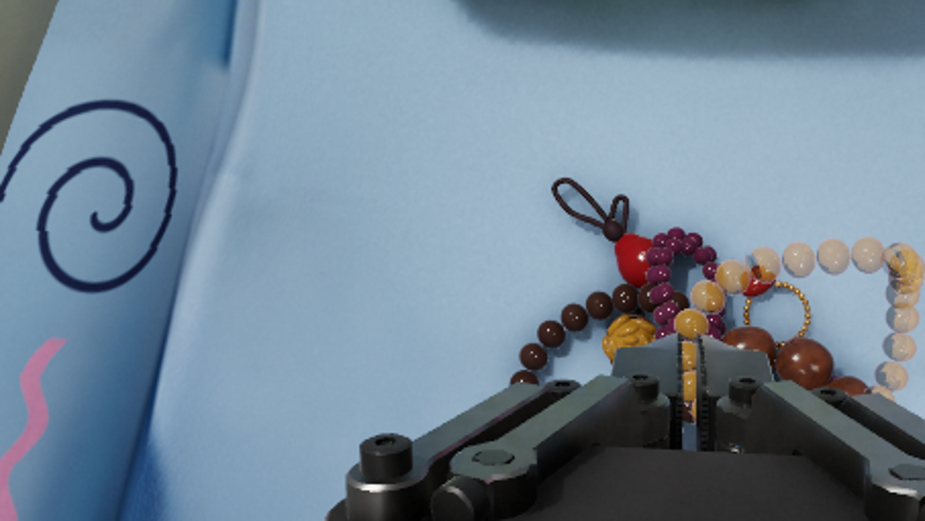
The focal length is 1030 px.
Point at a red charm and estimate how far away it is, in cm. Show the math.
Pixel: (613, 231)
Opposite edges: (576, 182), (650, 267)
Apparent span = √((650 - 576)² + (267 - 182)²) = 113 px
Actual span ≈ 4.0 cm
Depth = focal length · actual span / apparent span = 1030 · 4.0 / 113 = 36.5 cm
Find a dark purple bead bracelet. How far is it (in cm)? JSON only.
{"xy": [672, 246], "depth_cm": 34.0}
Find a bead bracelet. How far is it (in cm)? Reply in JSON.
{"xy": [903, 309], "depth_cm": 24.8}
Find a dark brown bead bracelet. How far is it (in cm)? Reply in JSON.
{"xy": [548, 334], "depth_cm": 34.3}
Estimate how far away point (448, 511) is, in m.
0.123
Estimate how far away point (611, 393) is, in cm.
15.5
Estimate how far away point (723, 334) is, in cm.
33.2
